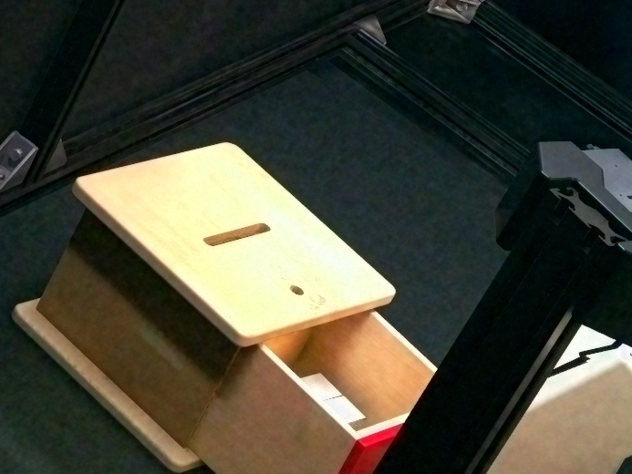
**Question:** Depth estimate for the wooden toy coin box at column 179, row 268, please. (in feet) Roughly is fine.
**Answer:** 7 ft

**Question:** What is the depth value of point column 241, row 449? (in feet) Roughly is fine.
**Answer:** 7 ft

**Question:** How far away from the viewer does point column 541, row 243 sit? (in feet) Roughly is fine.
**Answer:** 5 ft

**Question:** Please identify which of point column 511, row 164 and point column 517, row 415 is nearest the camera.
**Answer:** point column 517, row 415

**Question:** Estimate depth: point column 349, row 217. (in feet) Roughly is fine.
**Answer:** 8 ft

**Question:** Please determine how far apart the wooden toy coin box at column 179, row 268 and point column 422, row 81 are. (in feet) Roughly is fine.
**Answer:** 2 ft

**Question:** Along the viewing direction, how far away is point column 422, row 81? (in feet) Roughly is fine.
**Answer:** 9 ft

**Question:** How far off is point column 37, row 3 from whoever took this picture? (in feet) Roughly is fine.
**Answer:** 7 ft

